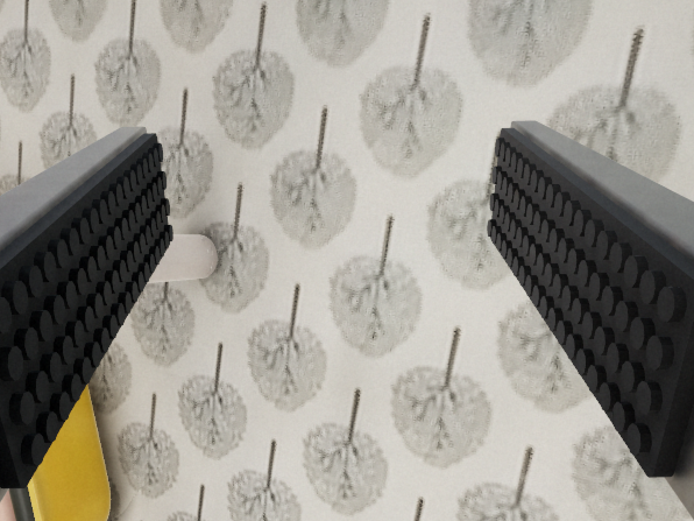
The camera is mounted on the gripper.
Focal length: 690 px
Q: Sideways and up-down adjustment to point the claw at the surface at (x=369, y=218)?
A) 21 mm right and 68 mm down
B) 21 mm right and 68 mm up
C) 21 mm left and 68 mm down
D) 21 mm left and 68 mm up
A: A
Q: How far apart are the jaw tips and the surface at (x=494, y=111)?
A) 366 mm
B) 203 mm
C) 112 mm
A: B
Q: Does the TCP fall short of the surface at (x=369, y=218) after 90 mm along its heading?
A) No
B) Yes
A: B
